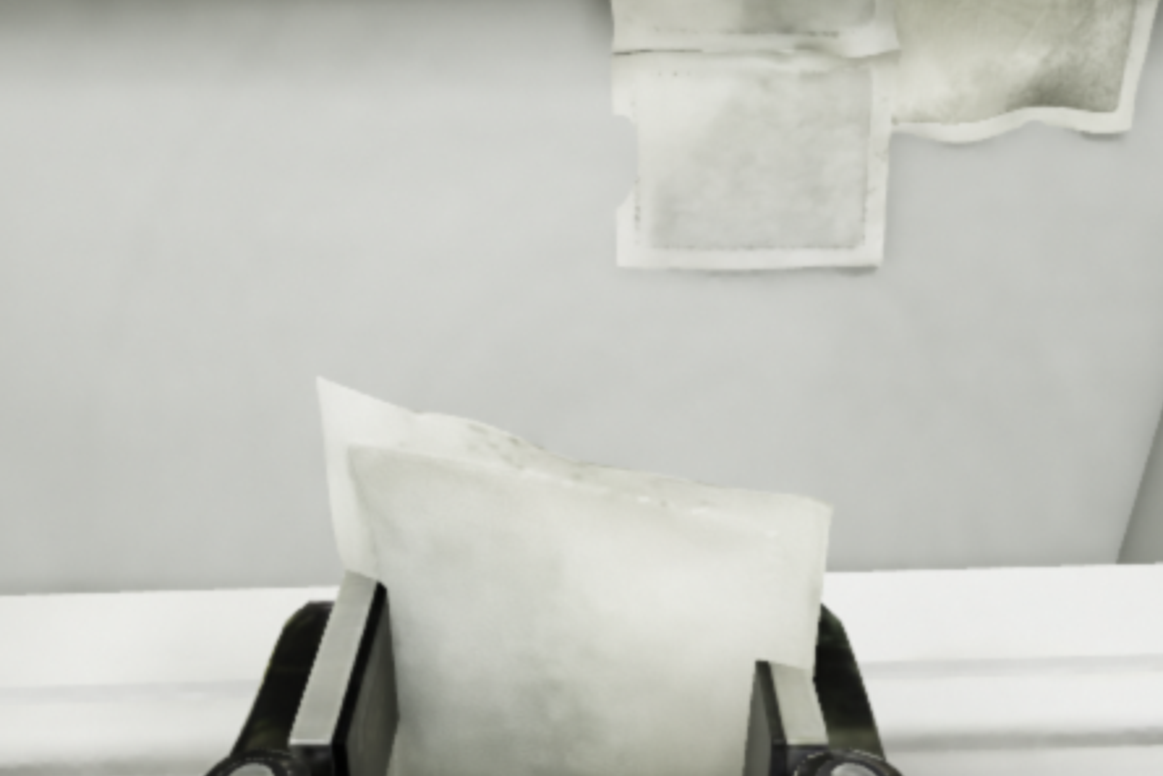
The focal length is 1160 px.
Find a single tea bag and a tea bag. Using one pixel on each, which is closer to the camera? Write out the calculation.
Single tea bag: at (560, 576), depth ~ 13.6 cm
Tea bag: at (1046, 6), depth ~ 30.0 cm
Comparison: 13.6 < 30.0
Answer: single tea bag
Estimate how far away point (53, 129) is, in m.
0.319
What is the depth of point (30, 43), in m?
0.306
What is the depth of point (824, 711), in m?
0.135
